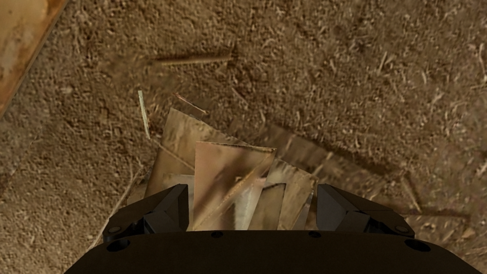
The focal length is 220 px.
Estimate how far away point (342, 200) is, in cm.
10.7
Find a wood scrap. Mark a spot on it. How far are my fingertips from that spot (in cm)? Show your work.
Where the fingertips would meet: at (251, 198), depth ≈ 14.4 cm
Wood scrap: at (237, 183), depth ≈ 18.5 cm
Ahead = object depth - fingertip depth = 18.5 - 14.4 = 4.1 cm
Right of the fingertips ≈ -1.1 cm
Down from the fingertips ≈ -0.1 cm
Distance = √(ahead² + right² + down²) = √(4.1² + (-1.1)² + (-0.1)²) = 4.2 cm
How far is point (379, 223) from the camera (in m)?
0.09
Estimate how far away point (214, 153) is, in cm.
18.0
